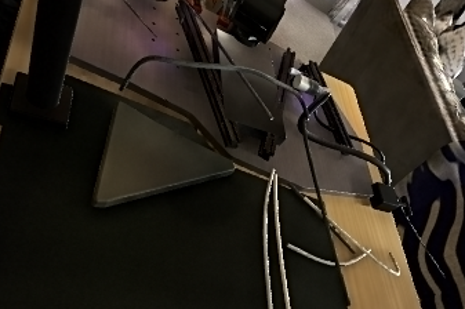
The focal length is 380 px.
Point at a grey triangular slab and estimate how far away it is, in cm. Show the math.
Position in the image: (151, 145)
Edge pixels: (103, 153), (211, 179)
Size in pixels = √((211 - 103)² + (179 - 153)²) = 111 px
True size ≈ 14.2 cm
Depth = focal length × true size / size in pixels = 380 × 14.2 / 111 = 48.6 cm
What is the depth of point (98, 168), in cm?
45.8
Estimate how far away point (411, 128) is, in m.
1.415
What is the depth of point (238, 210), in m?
0.550
